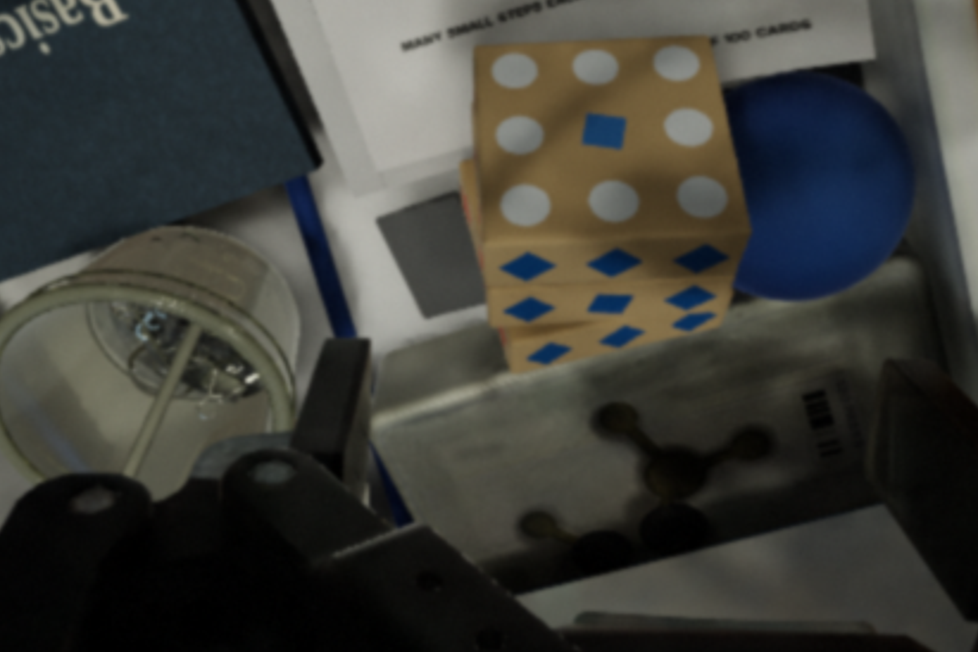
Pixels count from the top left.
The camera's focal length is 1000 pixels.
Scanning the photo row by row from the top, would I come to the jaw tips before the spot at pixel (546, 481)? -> yes
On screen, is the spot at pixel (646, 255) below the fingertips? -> no
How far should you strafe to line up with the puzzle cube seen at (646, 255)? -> 1.3 centimeters right
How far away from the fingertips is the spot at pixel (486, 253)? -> 4.8 centimeters
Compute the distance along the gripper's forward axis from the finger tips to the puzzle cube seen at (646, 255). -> 4.6 centimeters
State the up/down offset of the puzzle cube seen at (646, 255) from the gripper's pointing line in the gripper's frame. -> 0.4 centimeters up
